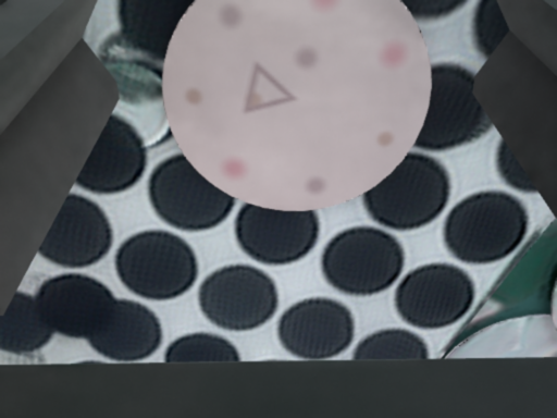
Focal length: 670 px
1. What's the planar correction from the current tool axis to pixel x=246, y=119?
0.009 m to the left; 0.020 m down
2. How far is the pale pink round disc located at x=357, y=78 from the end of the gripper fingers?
About 0.018 m
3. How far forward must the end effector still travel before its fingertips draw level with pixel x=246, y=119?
About 0.006 m
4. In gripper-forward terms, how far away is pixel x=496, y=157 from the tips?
About 0.010 m
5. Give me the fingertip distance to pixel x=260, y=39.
About 0.009 m
